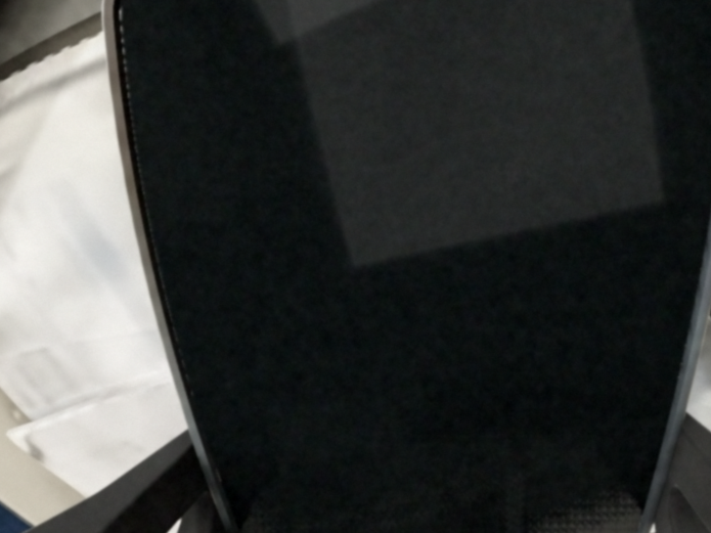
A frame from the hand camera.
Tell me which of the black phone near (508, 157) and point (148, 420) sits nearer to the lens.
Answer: the black phone near (508, 157)
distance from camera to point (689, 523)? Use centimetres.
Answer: 8.1 centimetres
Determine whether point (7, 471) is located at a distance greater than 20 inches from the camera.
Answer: no
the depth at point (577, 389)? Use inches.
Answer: 3.1 inches
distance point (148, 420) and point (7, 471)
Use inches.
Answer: 4.6 inches
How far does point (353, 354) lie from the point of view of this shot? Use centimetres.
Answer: 8.1 centimetres
